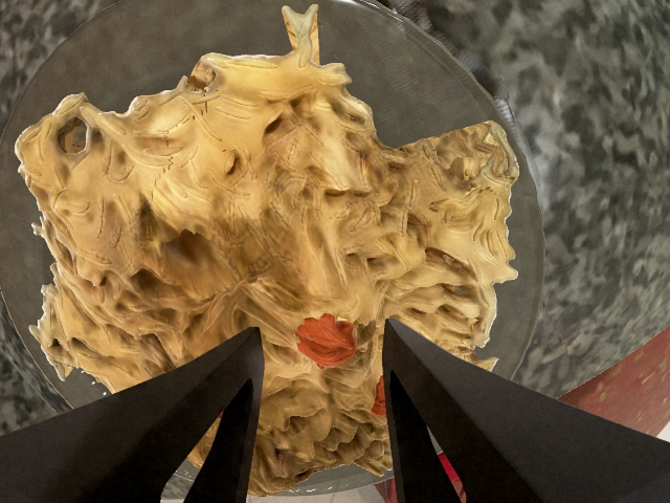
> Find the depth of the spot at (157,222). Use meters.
0.083 m from the camera.
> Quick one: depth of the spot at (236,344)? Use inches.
Approximately 2.9 in.
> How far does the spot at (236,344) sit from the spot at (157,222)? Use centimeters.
Just about 3.9 cm.
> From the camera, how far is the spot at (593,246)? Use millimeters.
Roughly 128 mm.
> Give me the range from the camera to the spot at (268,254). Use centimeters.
8.4 cm.
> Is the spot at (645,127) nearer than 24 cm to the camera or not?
Yes
